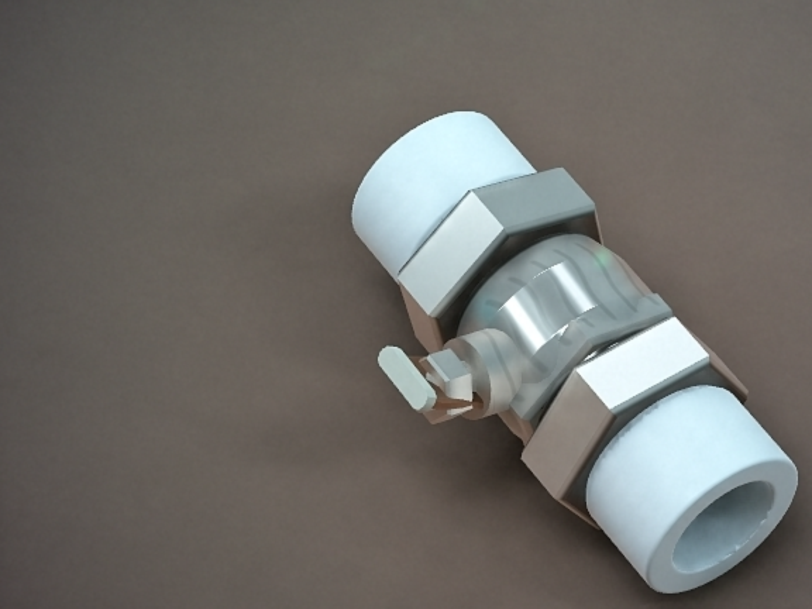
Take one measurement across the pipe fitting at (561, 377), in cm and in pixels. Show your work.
True size ~ 10.3 cm
Edge pixels: (381, 156), (722, 573)
Size in the image = sqrt((722 - 381)**2 + (573 - 156)**2) = 539 px
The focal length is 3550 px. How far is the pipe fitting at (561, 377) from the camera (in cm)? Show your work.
Distance = focal length * true size / size in the image = 3550 * 10.3 / 539 = 67.8 cm
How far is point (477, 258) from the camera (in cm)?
65.8
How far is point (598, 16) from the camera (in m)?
0.755
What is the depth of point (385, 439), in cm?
67.8
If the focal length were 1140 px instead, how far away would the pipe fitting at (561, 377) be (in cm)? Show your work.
Distance = focal length * true size / size in the image = 1140 * 10.3 / 539 = 21.8 cm
